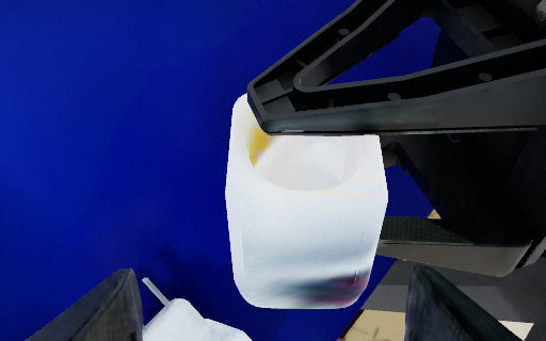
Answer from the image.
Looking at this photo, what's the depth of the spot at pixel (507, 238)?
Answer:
15 centimetres
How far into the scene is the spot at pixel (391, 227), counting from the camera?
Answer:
15 centimetres
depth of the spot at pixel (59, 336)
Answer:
7 centimetres
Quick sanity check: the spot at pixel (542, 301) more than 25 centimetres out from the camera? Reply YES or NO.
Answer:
YES
